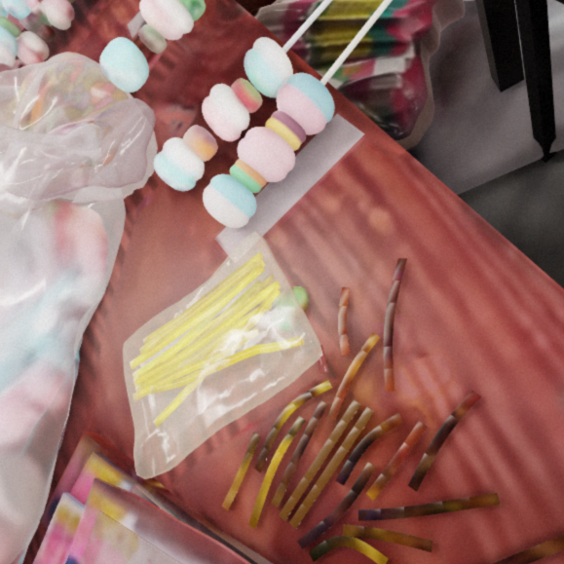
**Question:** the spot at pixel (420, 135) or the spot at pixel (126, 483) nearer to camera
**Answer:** The spot at pixel (126, 483)

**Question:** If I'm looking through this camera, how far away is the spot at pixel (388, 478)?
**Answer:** Roughly 189mm

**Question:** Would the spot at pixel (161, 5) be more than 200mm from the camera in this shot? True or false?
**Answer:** True

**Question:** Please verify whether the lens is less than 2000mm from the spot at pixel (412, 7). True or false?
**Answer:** True

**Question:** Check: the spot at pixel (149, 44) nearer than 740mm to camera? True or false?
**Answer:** True

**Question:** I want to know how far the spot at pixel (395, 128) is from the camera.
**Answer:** Roughly 914mm

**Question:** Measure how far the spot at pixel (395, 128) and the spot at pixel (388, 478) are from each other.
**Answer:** Roughly 827mm

